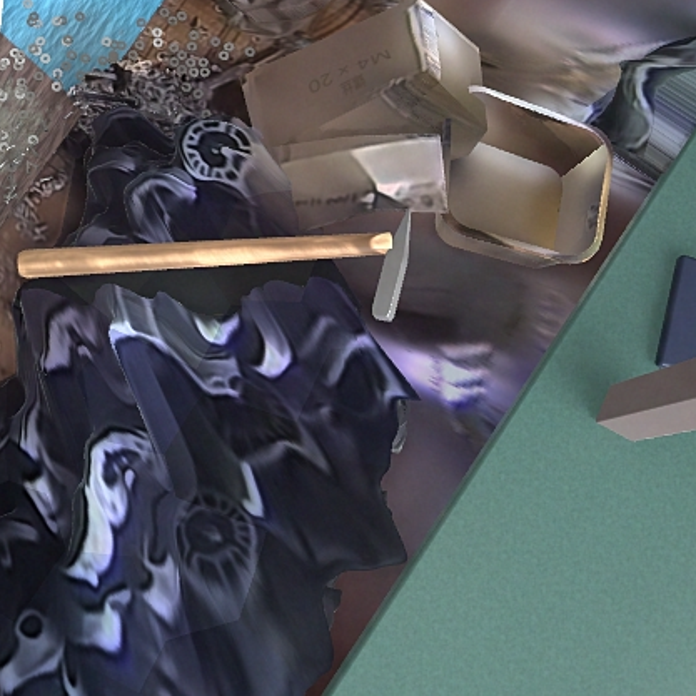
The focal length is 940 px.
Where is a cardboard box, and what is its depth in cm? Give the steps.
Pixel: (368, 119)
Edge pixels: (283, 171), (482, 82)
Span in pixels = √((482 - 283)² + (171 - 82)²) = 218 px
Actual span ≈ 19.5 cm
Distance from the camera = focal length × actual span / span in pixels = 940 × 19.5 / 218 = 84.1 cm
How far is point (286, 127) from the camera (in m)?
0.85
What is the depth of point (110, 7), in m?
0.91
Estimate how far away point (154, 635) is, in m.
0.73
